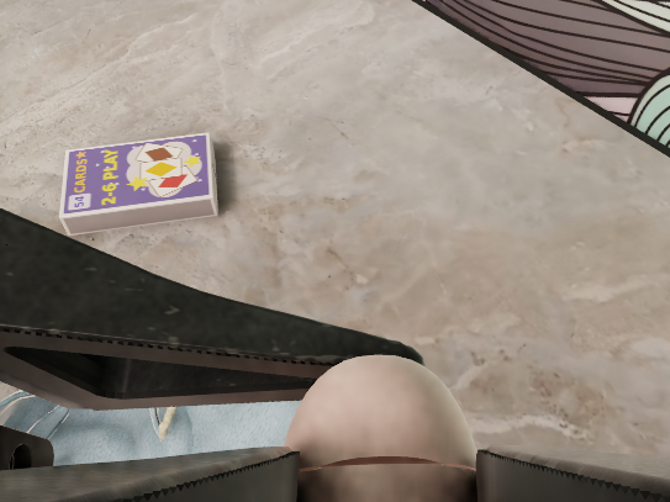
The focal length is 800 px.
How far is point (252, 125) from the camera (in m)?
0.54
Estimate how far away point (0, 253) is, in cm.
10.6
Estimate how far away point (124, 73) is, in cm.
57.2
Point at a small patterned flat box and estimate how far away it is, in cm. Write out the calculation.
Location: (127, 184)
Endpoints: (61, 193), (215, 174)
Size in the image = sqrt((215 - 61)**2 + (193 - 174)**2) = 155 px
True size ~ 9.1 cm
Distance = focal length * true size / size in the image = 800 * 9.1 / 155 = 47.0 cm
